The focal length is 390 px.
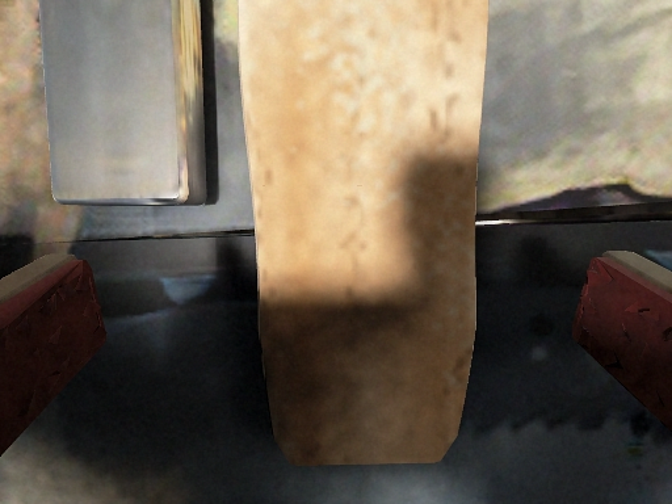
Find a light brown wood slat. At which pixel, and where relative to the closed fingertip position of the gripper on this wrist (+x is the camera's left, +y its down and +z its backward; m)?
[364, 314], offset (-0.007, 0.009, -0.037)

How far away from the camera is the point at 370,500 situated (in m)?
0.138

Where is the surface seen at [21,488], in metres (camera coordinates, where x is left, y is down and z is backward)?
(0.109, 0.082, -0.136)

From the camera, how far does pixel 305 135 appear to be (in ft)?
0.338

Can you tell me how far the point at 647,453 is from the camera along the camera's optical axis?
13.7cm

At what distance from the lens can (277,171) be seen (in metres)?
0.103

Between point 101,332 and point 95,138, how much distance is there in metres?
0.061

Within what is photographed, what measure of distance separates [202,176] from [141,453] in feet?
0.319

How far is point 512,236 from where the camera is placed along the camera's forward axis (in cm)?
13.0

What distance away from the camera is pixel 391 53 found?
0.335ft

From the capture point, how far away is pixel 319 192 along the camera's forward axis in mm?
105

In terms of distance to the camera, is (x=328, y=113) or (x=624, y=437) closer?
(x=328, y=113)

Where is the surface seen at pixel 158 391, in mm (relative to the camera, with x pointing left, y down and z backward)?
(60, 47, -133)

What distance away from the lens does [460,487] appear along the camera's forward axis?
0.137 metres

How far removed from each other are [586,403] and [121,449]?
0.527 ft

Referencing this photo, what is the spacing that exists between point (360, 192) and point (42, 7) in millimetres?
95

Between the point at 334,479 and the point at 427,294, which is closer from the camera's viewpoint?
the point at 427,294
